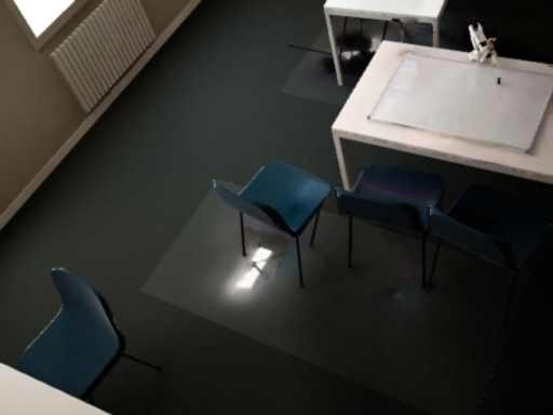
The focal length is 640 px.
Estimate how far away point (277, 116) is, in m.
4.954
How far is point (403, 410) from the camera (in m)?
3.373
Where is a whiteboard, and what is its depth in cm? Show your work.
Location: (520, 98)
Opposite edges: (387, 81), (544, 115)
Span in the image = sqrt((544 - 387)**2 + (115 - 81)**2) = 161 px
Actual span ~ 89.7 cm
Depth = focal length * actual span / span in the image = 640 * 89.7 / 161 = 356.6 cm
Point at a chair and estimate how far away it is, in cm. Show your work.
Location: (472, 219)
Opposite edges: (429, 215), (524, 269)
Span in the image = sqrt((524 - 429)**2 + (269 - 215)**2) = 109 px
Actual span ~ 55.0 cm
Depth = focal length * actual span / span in the image = 640 * 55.0 / 109 = 322.9 cm
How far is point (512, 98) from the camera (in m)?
3.535
